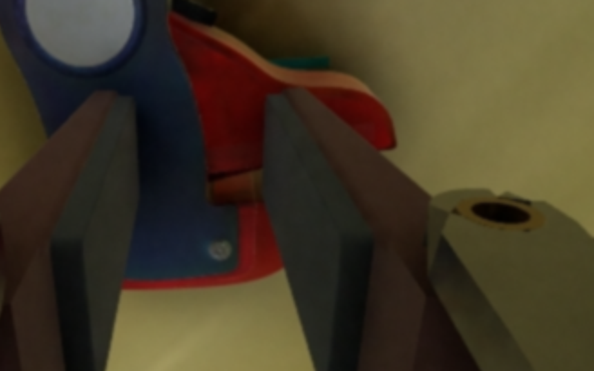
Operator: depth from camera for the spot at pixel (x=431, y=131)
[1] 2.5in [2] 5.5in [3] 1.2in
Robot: [2]
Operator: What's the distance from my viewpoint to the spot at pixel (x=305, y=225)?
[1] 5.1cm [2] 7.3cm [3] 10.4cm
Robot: [2]
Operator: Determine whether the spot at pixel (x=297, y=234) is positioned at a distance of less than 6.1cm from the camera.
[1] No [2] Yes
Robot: [1]
